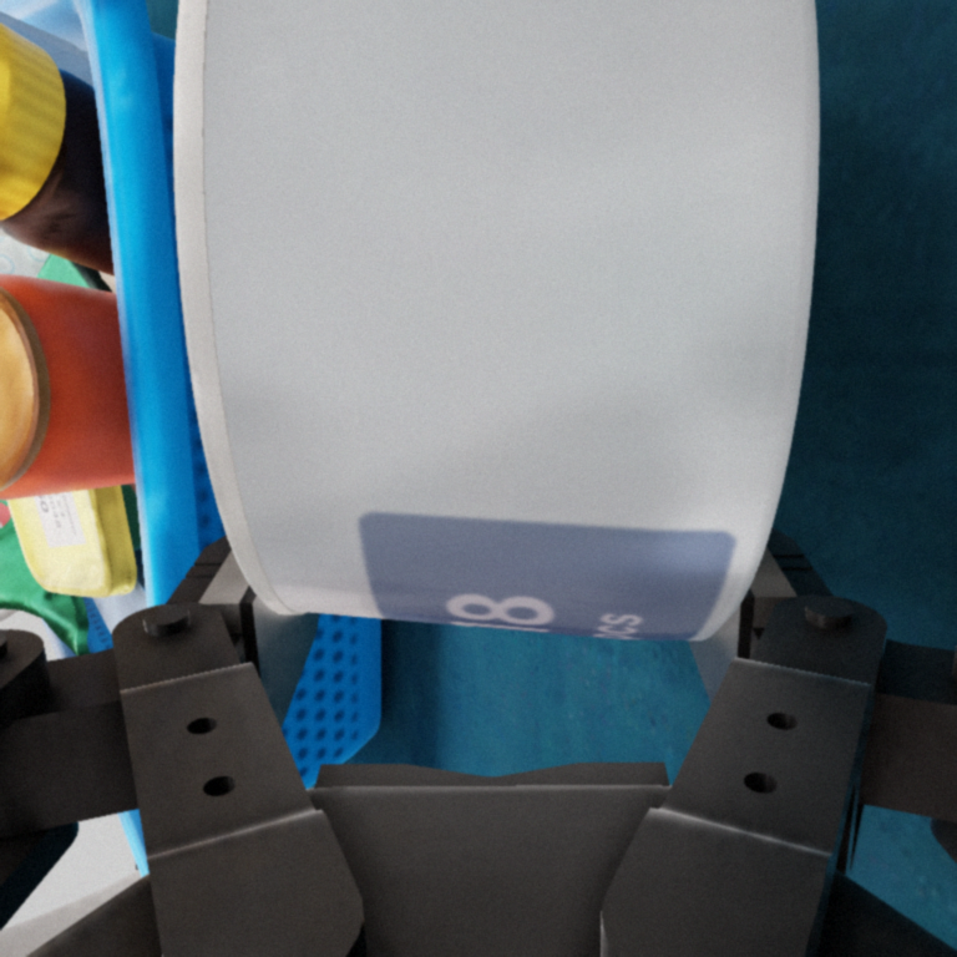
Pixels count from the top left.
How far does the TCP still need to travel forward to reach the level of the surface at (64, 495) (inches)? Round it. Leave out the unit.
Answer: 7
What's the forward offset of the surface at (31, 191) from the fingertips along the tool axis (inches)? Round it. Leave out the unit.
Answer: 4
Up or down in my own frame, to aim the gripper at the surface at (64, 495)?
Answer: down
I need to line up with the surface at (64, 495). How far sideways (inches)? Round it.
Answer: left 6
